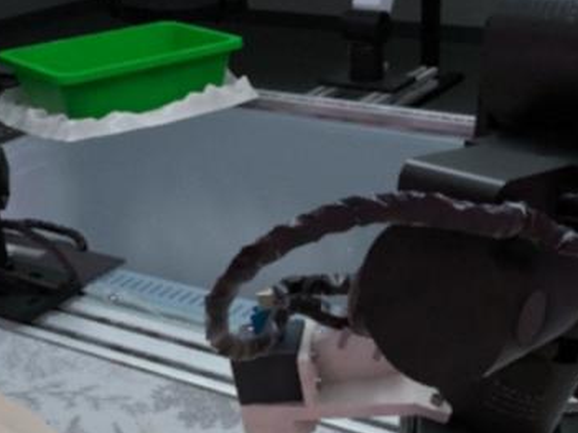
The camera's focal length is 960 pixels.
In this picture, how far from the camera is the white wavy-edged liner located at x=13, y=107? 133.7 centimeters
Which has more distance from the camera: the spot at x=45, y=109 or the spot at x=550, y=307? the spot at x=45, y=109
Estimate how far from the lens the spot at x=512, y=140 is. 34.8 centimeters
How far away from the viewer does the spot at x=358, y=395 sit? 39.7 centimeters
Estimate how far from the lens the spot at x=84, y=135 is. 124.4 centimeters
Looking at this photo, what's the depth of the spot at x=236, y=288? 27.4 centimeters
